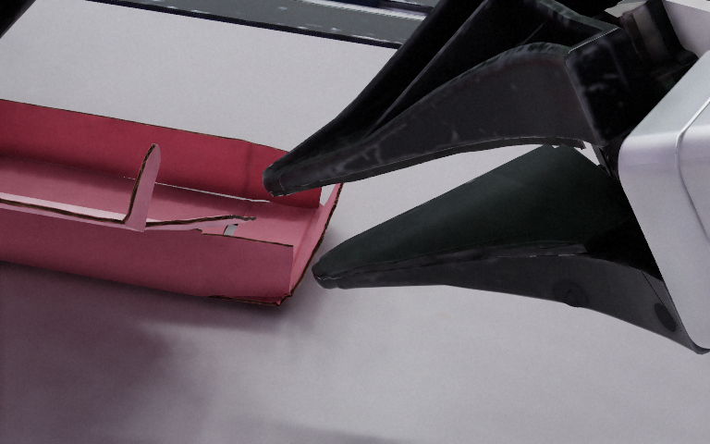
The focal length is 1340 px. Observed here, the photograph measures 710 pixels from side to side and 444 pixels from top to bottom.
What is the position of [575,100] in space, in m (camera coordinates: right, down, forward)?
(0.043, -0.024, 0.264)

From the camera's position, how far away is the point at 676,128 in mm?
214

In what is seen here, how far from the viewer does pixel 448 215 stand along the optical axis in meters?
0.352

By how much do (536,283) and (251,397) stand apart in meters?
0.094

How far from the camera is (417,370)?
396mm

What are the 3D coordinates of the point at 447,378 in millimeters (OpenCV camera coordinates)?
(27, 46, 394)

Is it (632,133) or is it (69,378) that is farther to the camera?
(69,378)

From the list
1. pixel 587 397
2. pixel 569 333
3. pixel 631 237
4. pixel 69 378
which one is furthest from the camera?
pixel 569 333

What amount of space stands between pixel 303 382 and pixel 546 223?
0.318ft

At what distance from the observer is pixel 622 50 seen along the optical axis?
0.259 metres

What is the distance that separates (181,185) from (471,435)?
0.555 feet

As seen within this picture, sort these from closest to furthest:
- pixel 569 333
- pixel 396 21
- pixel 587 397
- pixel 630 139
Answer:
pixel 630 139
pixel 587 397
pixel 569 333
pixel 396 21

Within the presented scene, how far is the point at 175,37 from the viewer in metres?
0.651

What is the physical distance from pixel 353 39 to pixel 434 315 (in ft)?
0.939

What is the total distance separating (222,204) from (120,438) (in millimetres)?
149

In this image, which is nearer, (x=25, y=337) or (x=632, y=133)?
(x=632, y=133)

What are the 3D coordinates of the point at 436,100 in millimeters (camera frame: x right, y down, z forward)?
(19, -28, 304)

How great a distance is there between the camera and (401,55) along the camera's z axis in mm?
350

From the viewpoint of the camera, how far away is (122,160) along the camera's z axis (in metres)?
0.486

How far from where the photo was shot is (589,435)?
376mm

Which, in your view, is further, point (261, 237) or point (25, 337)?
point (261, 237)

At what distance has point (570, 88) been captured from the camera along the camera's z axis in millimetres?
263

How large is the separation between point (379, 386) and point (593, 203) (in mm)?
97
